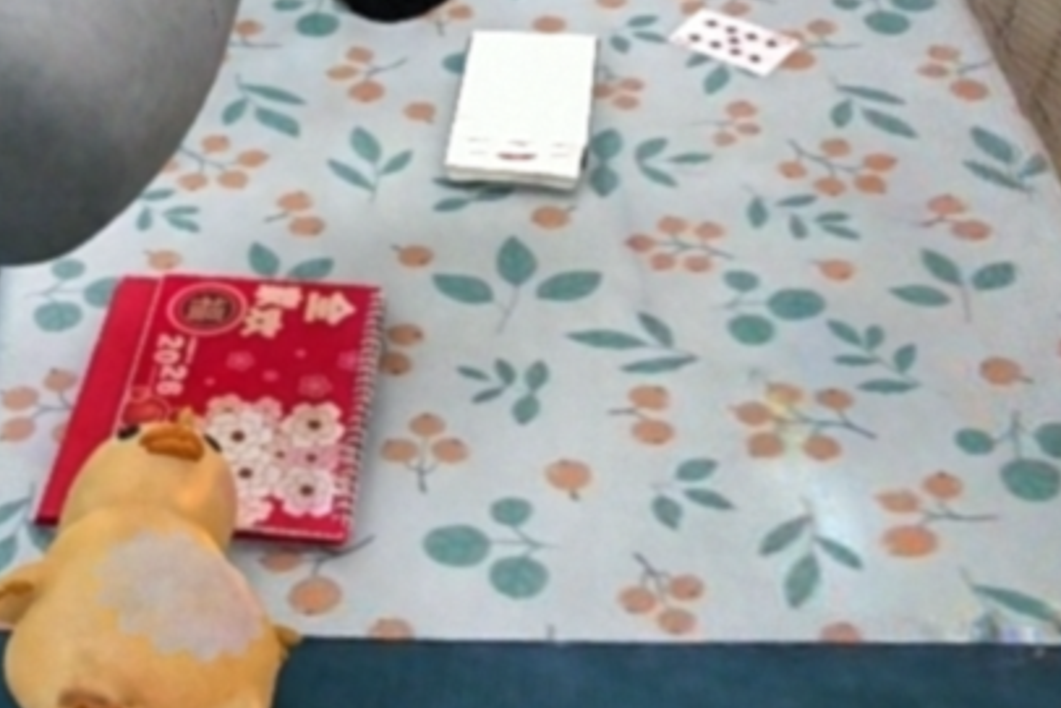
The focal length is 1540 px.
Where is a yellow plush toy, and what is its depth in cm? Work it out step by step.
Pixel: (150, 683)
Opposite edges: (8, 680), (248, 580)
Apparent span = √((248 - 8)² + (680 - 580)²) = 260 px
Actual span ≈ 12.0 cm
Distance from the camera = focal length × actual span / apparent span = 1540 × 12.0 / 260 = 71.1 cm
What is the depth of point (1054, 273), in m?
0.98
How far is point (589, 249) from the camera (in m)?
1.01
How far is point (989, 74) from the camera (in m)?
1.13
